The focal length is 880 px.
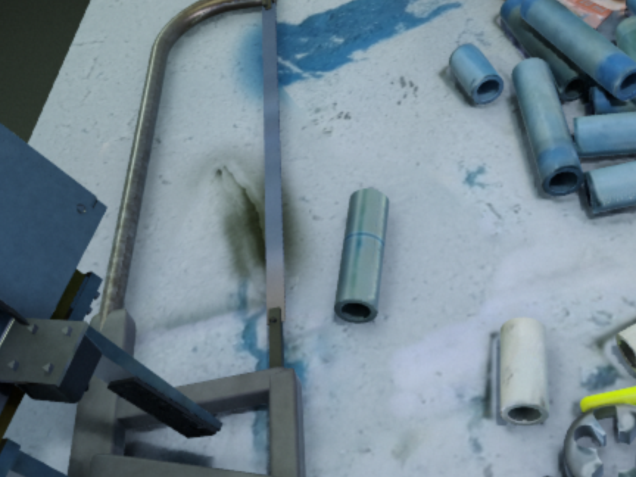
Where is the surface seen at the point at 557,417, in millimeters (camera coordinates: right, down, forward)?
(117, 87, 424)

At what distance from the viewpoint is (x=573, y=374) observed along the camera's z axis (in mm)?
436

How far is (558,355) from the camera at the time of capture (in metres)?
0.45

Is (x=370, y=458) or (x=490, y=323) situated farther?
(x=490, y=323)

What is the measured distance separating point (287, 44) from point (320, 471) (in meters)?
0.35

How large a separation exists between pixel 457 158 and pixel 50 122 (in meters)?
0.32

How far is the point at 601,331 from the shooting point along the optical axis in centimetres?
44.7

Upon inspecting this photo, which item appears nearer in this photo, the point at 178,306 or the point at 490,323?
the point at 490,323

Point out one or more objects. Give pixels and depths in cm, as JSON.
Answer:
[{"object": "short white tube", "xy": [524, 410], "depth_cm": 42.7}, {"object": "long blue tube", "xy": [571, 39], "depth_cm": 53.2}]

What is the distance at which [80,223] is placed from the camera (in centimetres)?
38.2

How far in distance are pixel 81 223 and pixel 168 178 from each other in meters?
0.23

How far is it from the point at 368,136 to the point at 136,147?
160mm

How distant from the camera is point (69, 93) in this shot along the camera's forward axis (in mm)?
705

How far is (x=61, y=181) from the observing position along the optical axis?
0.38 m

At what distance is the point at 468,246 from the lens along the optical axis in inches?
19.88

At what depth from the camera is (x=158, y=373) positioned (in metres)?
0.51

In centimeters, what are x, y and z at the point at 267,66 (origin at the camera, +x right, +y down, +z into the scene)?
(-3.6, -12.3, 64.3)

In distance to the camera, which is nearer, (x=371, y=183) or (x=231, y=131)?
(x=371, y=183)
